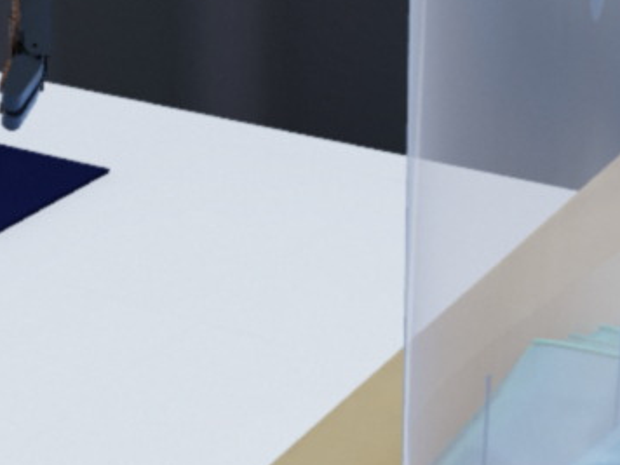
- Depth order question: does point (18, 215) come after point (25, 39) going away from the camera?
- yes
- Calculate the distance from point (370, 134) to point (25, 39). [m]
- Approximately 1.98m.
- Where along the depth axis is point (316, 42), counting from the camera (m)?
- Depth: 2.91m.
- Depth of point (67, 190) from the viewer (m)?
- Roughly 2.73m.
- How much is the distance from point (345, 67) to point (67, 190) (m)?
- The distance is about 0.50m.
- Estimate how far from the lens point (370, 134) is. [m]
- The camera is 2.92m from point (370, 134).
